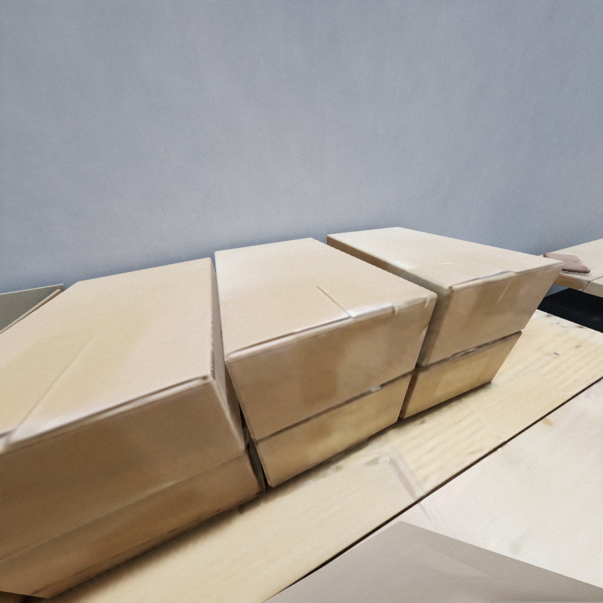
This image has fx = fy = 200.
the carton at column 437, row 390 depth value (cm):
15.0
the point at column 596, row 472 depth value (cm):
12.2
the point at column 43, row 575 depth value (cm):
8.4
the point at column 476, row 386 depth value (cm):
17.3
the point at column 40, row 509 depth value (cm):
6.5
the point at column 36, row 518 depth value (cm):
6.6
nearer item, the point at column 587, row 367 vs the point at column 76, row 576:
point at column 76, row 576
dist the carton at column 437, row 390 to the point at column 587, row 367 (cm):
17.1
